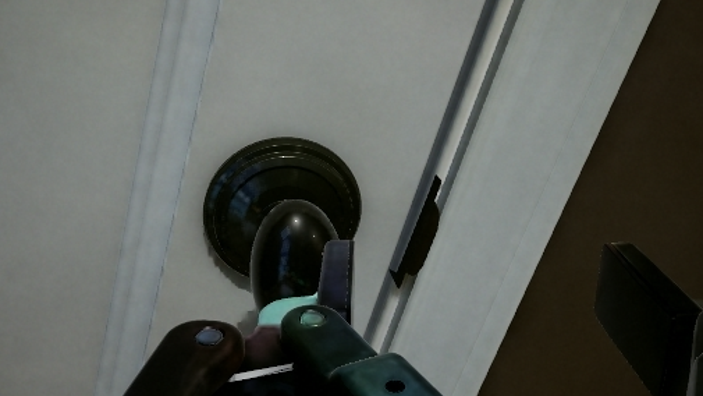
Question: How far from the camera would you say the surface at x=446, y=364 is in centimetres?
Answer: 32.1

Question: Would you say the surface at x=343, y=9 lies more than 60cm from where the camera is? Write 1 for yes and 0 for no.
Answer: 0

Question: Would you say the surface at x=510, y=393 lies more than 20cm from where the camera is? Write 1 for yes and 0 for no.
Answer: 1

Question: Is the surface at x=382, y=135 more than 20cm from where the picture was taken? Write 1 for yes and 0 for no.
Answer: 1

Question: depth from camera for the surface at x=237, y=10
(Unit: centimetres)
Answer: 24.3

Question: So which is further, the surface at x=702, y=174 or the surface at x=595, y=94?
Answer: surface at x=702, y=174

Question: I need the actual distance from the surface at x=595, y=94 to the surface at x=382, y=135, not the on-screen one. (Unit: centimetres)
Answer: 9.3

